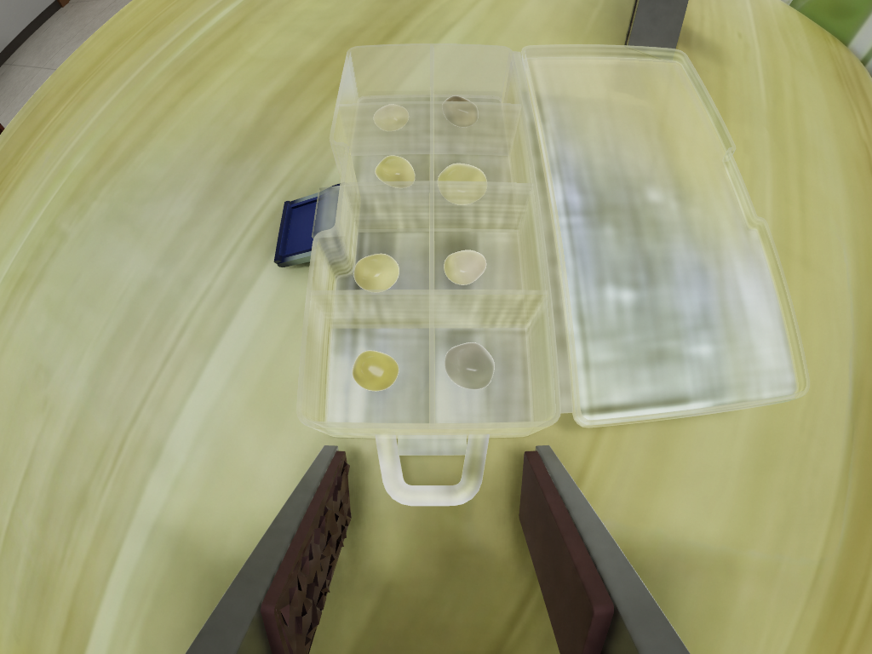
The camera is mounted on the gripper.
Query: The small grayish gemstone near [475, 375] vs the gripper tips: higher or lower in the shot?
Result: Higher.
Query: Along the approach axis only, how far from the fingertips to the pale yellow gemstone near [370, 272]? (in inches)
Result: 1.5 in.
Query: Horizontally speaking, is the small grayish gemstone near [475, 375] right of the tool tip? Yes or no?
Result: Yes.
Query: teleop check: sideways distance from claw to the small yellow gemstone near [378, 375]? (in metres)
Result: Left: 0.016 m.
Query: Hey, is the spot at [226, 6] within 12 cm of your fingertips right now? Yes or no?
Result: No.
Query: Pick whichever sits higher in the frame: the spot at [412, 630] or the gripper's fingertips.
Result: The gripper's fingertips.
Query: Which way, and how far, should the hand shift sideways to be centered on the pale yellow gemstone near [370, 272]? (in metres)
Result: Left: 0.020 m.
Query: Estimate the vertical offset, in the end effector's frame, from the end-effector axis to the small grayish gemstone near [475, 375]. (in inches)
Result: Up: 0.9 in.
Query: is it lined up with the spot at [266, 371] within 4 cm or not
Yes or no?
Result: No.
